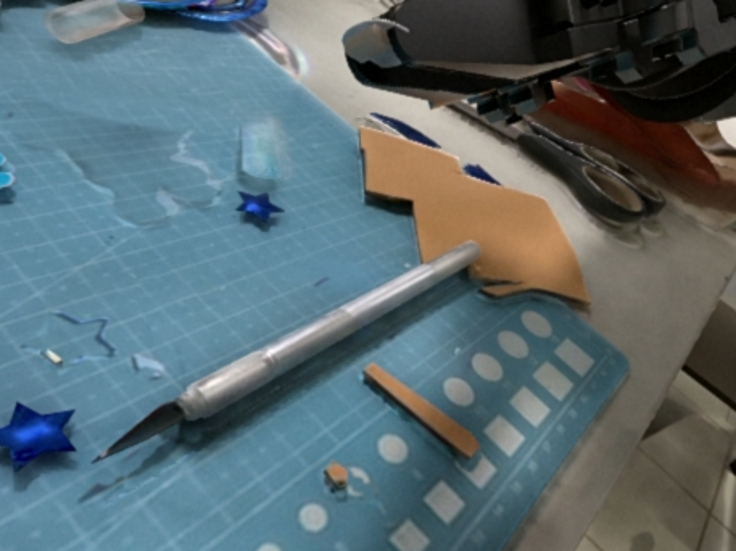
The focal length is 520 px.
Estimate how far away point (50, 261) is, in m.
0.125
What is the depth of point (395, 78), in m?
0.088
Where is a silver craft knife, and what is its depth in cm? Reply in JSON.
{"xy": [227, 379], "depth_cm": 11.2}
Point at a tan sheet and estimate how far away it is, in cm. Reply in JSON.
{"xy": [393, 165], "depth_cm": 21.7}
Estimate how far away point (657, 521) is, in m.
1.199
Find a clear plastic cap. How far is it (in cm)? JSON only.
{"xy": [76, 26], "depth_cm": 18.1}
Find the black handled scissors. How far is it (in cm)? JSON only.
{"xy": [620, 192], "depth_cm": 29.9}
